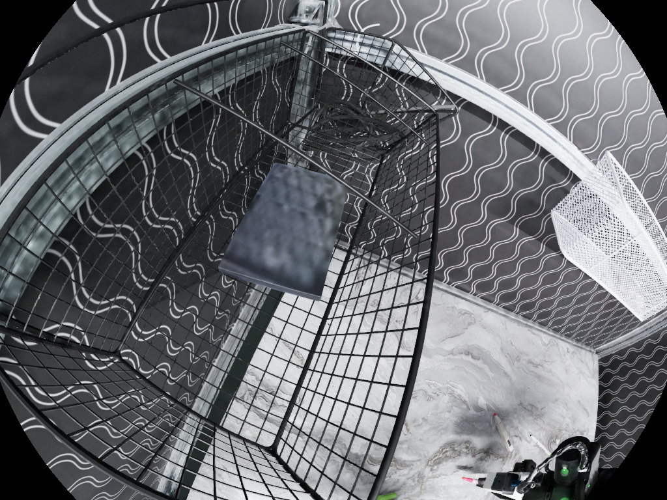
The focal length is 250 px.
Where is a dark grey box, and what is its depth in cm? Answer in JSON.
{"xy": [273, 252], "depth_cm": 16.9}
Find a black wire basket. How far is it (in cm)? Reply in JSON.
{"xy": [132, 99], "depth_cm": 6.5}
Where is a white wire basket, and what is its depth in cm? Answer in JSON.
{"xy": [571, 259], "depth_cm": 20.4}
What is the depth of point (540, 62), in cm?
16.3
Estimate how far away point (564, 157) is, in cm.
20.0
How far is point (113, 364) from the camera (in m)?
0.136
